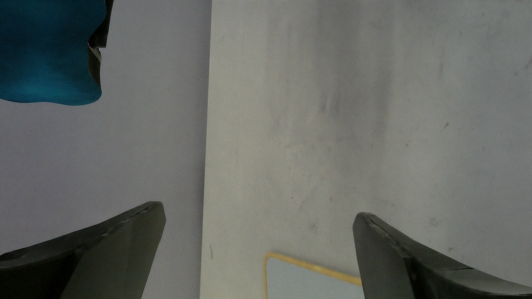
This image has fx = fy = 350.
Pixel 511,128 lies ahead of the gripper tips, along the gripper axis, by 2.6 inches.
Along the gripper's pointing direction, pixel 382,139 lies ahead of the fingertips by 4.8 inches.
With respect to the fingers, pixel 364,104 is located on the right.
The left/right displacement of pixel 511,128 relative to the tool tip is 5.5 inches right.
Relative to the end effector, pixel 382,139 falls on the right.
